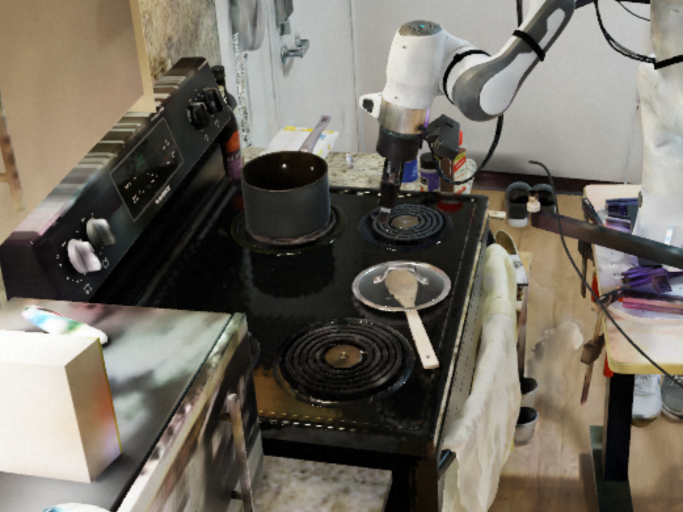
Operator: Give me a length estimate for the clear lid near (407, 277). Answer in a sentence.
Robot: I make the clear lid near (407, 277) about 0.18 m.
Operator: the depth at the black pot? Tell me briefly.
Robot: Roughly 2.02 m.
